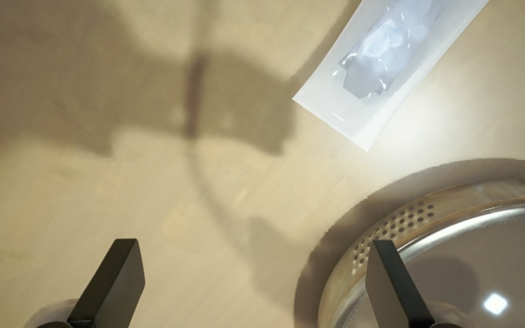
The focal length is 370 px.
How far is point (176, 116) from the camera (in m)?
0.19
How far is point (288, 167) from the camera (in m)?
0.20
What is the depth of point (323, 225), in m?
0.21
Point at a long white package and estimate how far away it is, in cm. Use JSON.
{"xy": [361, 66], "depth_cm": 16.0}
